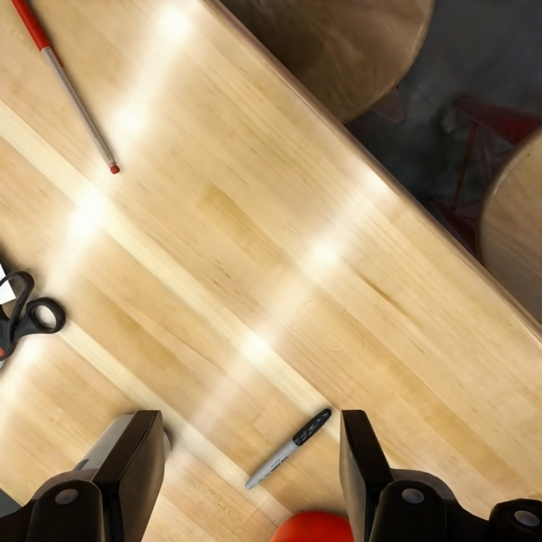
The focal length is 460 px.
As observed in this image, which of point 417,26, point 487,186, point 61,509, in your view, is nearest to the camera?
point 61,509

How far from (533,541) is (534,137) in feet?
2.109

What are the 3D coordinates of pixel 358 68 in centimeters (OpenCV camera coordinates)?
(11.6, -27.0, 61.7)

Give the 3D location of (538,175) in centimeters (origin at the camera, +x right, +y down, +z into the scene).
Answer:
(35.4, -12.6, 61.6)

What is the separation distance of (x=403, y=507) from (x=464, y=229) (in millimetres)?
883

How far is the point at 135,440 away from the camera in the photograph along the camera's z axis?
113 mm

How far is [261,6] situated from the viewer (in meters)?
0.615

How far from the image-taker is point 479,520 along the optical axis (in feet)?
0.291

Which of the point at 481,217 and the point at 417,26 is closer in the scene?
the point at 417,26

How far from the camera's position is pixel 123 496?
0.098 meters

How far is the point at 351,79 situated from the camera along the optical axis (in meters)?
0.624

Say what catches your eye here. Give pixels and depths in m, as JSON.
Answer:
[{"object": "marker", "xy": [276, 458], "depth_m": 0.457}, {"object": "pen", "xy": [79, 107], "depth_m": 0.376}, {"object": "black scissors", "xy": [7, 327], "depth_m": 0.463}]

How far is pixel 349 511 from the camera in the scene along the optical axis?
4.56 inches

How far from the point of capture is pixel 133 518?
0.102 meters

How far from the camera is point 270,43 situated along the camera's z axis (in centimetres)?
62.9

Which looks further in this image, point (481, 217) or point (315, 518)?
point (481, 217)

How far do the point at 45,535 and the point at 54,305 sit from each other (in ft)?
1.359

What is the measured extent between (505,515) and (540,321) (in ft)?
2.291
